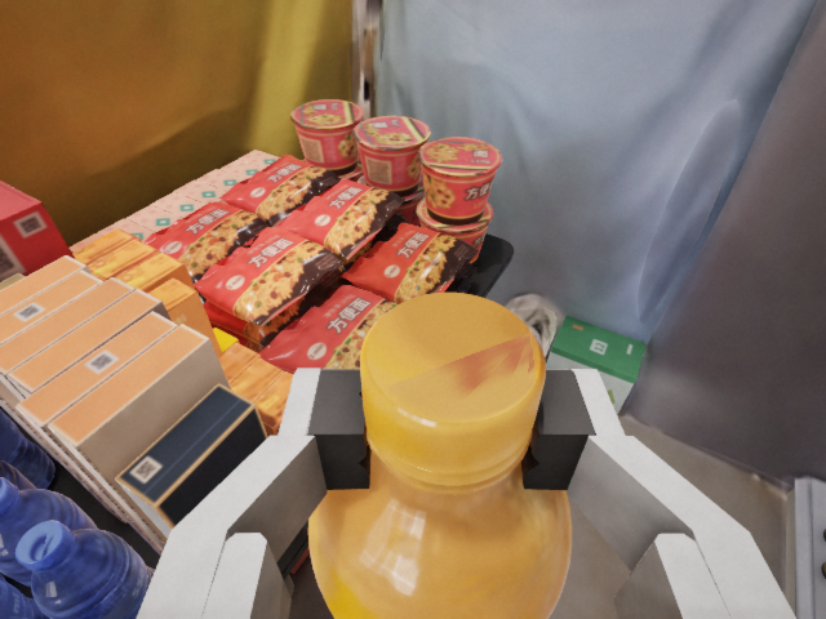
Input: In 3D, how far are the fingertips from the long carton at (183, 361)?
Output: About 12.4 in.
